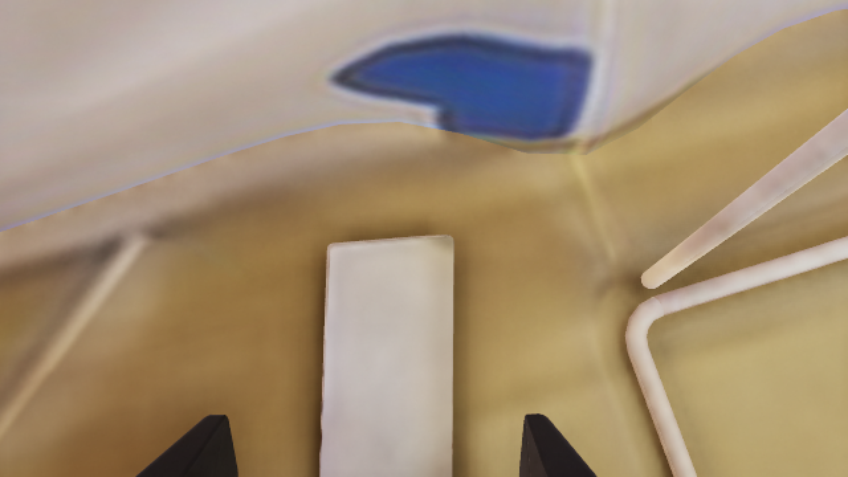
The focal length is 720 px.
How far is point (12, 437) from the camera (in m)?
0.143
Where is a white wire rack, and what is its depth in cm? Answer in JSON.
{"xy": [652, 400], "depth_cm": 13.9}
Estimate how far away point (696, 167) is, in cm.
15.3
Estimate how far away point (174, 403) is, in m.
0.144
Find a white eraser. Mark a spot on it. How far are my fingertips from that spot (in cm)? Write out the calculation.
Where the fingertips would meet: pixel (377, 443), depth ~ 11.1 cm
White eraser: pixel (402, 376), depth ~ 13.5 cm
Ahead = object depth - fingertip depth = 13.5 - 11.1 = 2.4 cm
Right of the fingertips ~ 0.3 cm
Down from the fingertips ~ -0.6 cm
Total distance = sqrt(ahead**2 + right**2 + down**2) = sqrt(2.4**2 + 0.3**2 + (-0.6)**2) = 2.5 cm
